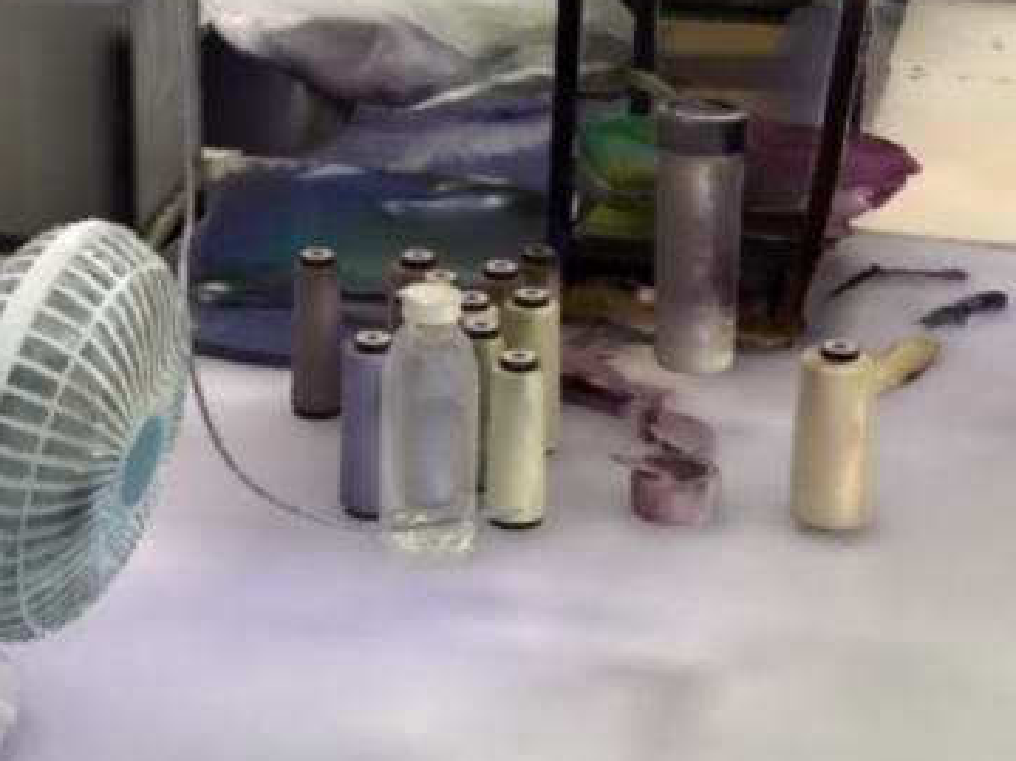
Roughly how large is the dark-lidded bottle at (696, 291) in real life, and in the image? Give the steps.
Actual size: about 18.2 cm
Opposite edges: (694, 375), (700, 155)
Size in the image = sqrt((700 - 694)^2 + (375 - 155)^2) = 220 px
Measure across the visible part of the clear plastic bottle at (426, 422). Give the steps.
Actual size: about 6.3 cm
Opposite edges: (382, 422), (477, 422)
Size in the image = 477 - 382 = 95 px
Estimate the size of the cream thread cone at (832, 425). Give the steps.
Actual size: about 13.1 cm
Opposite edges: (829, 531), (836, 339)
Size in the image = sqrt((836 - 829)^2 + (531 - 339)^2) = 192 px
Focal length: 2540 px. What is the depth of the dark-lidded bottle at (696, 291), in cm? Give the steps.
Distance = focal length * actual size / size in the image = 2540 * 18.2 / 220 = 210.1 cm
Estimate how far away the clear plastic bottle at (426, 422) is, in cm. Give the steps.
Distance = focal length * actual size / size in the image = 2540 * 6.3 / 95 = 168.4 cm
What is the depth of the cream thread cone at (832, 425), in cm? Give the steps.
Distance = focal length * actual size / size in the image = 2540 * 13.1 / 192 = 173.3 cm
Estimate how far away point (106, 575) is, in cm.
137.3
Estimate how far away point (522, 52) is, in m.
2.94
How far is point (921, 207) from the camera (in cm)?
248.4
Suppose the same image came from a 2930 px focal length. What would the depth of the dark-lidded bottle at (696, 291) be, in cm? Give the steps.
Distance = focal length * actual size / size in the image = 2930 * 18.2 / 220 = 242.4 cm
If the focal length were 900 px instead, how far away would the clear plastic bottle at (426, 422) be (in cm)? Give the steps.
Distance = focal length * actual size / size in the image = 900 * 6.3 / 95 = 59.7 cm
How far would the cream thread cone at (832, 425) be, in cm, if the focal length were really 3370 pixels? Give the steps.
Distance = focal length * actual size / size in the image = 3370 * 13.1 / 192 = 229.9 cm
